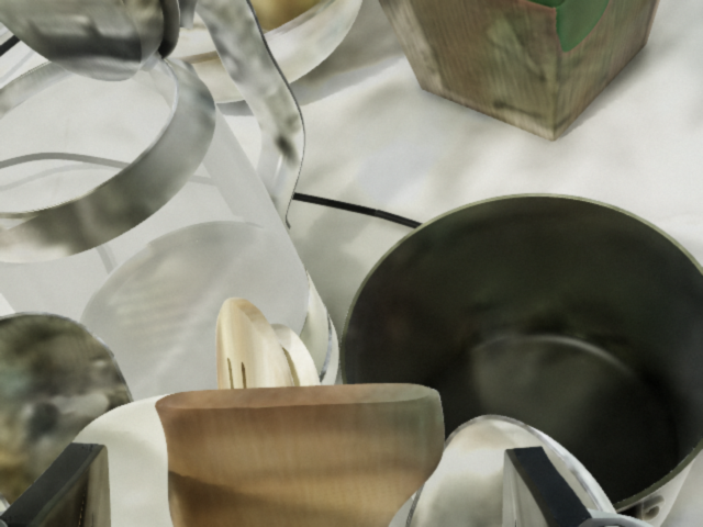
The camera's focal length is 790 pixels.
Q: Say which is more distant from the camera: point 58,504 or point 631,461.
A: Point 631,461.
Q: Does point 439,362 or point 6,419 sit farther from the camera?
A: Point 439,362.
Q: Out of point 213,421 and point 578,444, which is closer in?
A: Point 213,421.
